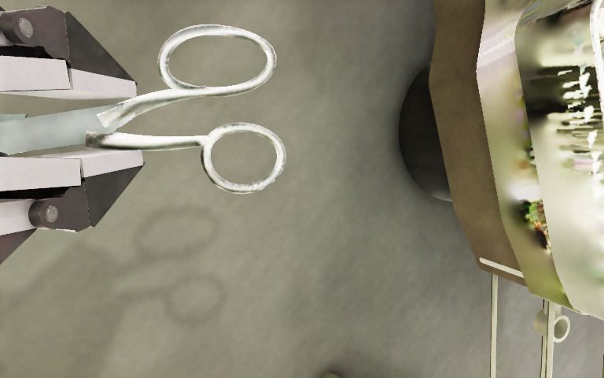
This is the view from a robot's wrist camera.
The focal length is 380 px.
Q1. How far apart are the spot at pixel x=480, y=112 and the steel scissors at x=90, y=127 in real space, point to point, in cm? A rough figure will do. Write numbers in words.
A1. Nineteen centimetres

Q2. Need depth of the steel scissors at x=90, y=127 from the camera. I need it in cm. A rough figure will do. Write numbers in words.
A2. Fourteen centimetres

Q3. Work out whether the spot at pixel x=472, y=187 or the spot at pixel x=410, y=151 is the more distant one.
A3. The spot at pixel x=410, y=151

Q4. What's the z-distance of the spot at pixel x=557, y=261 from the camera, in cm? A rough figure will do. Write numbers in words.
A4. Nineteen centimetres

